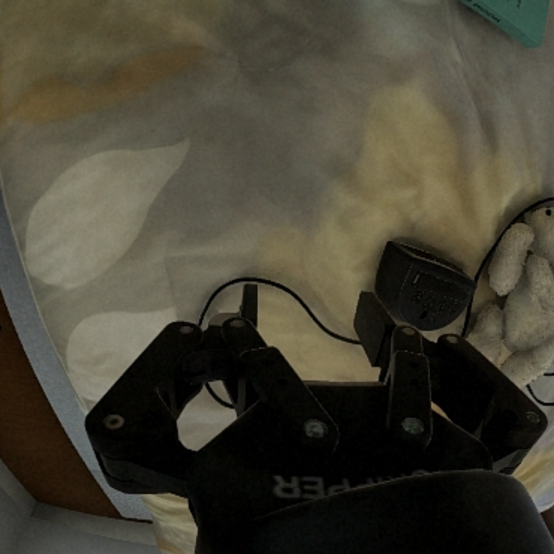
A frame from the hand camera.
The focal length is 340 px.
- In this image, how far are the gripper's fingertips from the black alarm clock @ 421,285? Reply in plain English.
- My estimate: 13.5 centimeters.
- How far would the fingers have to move in a straight line to touch the spot at 454,153? Reply in plain English.
- 18.9 centimeters from the fingertips.
- What's the hand-relative offset to the white plush bear @ 553,244? Reply in plain English.
- Roughly 24.7 centimeters right, 2.4 centimeters up and 6.7 centimeters forward.
- Tell me the sideways distance I'd have to cover to line up with the spot at 289,54. Reply in plain English.
- Estimate: 0.4 centimeters left.
